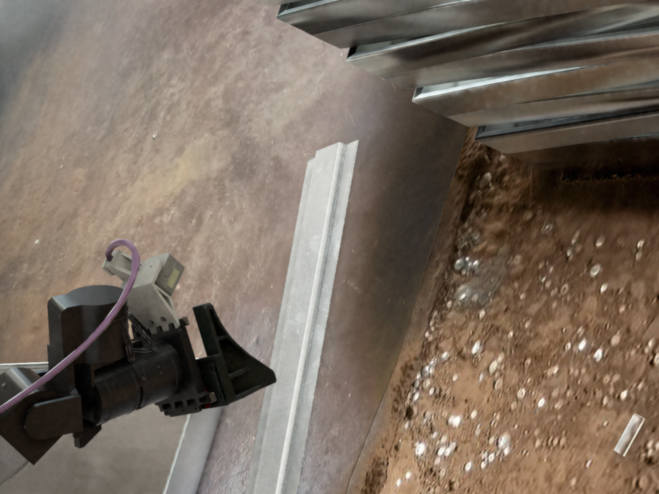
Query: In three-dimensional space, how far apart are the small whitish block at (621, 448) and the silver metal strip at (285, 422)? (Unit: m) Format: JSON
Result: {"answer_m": 0.46}
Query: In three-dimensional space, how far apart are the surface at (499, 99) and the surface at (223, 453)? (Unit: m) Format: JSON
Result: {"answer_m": 0.56}
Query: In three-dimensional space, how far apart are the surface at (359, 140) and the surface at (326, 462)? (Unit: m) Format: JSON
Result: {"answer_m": 0.38}
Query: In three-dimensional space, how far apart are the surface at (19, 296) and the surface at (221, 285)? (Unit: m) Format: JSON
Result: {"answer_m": 0.47}
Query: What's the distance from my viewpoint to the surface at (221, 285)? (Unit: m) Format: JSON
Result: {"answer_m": 2.06}
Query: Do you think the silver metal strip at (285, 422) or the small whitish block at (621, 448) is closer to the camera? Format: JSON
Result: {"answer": "small whitish block"}
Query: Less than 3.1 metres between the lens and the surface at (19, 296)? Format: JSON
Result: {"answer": true}
